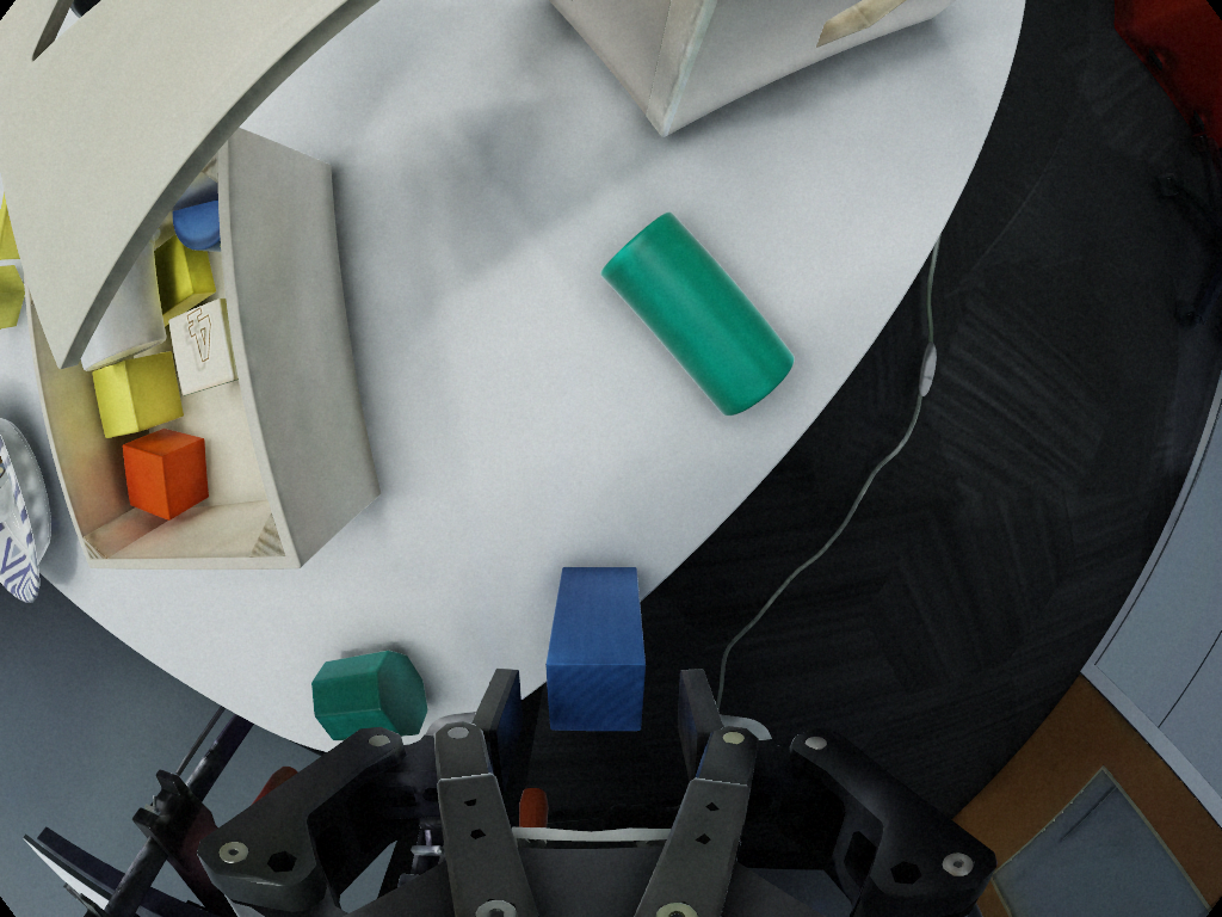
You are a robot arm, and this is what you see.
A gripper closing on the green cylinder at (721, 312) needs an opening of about 3.0 centimeters.
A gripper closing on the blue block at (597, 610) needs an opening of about 2.9 centimeters.
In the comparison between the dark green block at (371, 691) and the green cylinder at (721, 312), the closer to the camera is the green cylinder.
